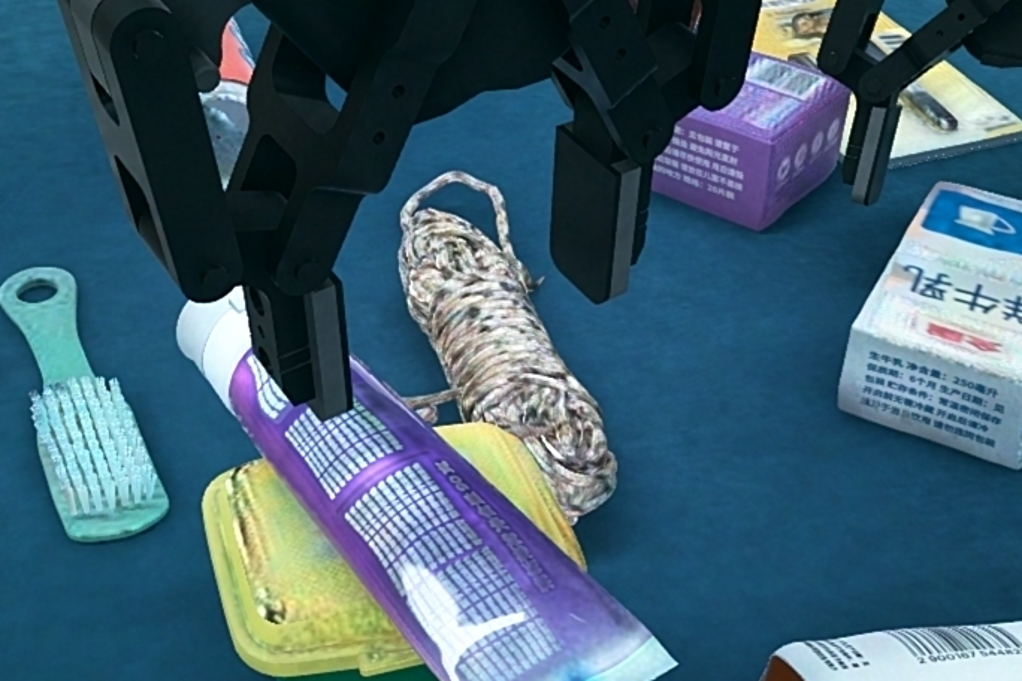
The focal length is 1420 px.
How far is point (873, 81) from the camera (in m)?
0.53
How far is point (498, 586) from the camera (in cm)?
32.2
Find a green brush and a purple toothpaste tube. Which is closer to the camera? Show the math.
Green brush: at (109, 499), depth ≈ 46.8 cm
Purple toothpaste tube: at (510, 624), depth ≈ 31.6 cm
Comparison: 31.6 < 46.8
Closer: purple toothpaste tube
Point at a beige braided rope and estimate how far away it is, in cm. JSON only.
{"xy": [475, 274], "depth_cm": 51.6}
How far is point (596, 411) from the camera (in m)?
0.47
